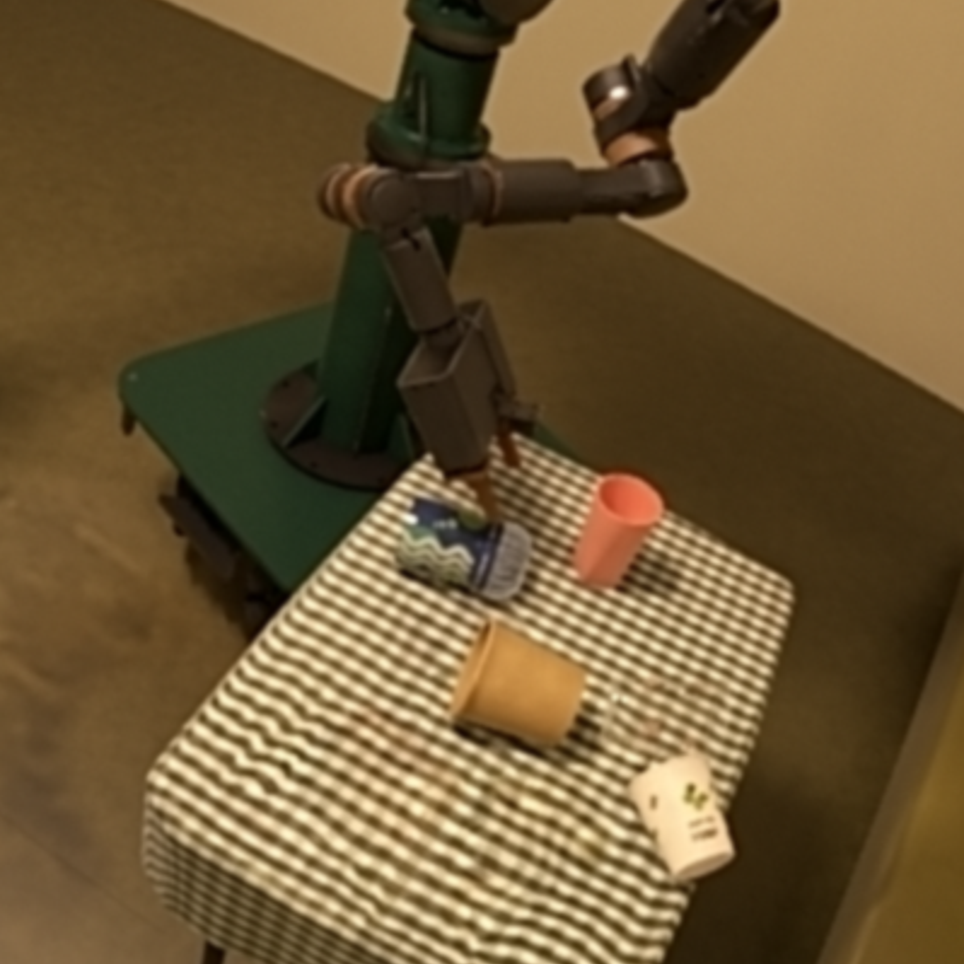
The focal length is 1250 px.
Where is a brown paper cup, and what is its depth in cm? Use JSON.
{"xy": [523, 684], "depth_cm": 98.7}
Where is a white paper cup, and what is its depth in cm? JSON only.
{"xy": [658, 796], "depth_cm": 95.9}
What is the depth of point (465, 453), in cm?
102.6
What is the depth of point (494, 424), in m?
1.065
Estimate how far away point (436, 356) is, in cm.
102.8
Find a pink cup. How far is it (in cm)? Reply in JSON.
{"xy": [634, 503], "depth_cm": 118.0}
